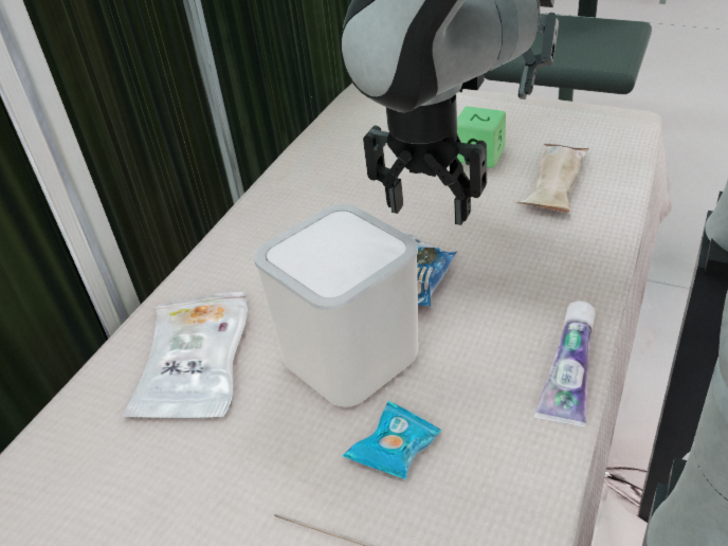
Question: In the actual world, the bright blue snack packet near (399, 437) is how far from the silver white snack bag near (194, 326), in mm?
Answer: 315mm

Question: In the actual world, the surface at (345, 335) is how far from the purple toothpaste tube near (569, 385), in mm?
Answer: 260mm

Question: In the actual world, the surface at (513, 62) is how far from the brown snack packet near (559, 171), in mm?
Answer: 1081mm

Question: In the actual world, the white trash bin near (315, 271) is how far from the surface at (561, 79), in mm?
Answer: 1508mm

Question: In the actual world, the surface at (558, 407) is how far from the surface at (721, 259), in mm?
Answer: 329mm

Question: In the actual world, the surface at (693, 331) is how far from the surface at (695, 361), in mm?
Answer: 58mm

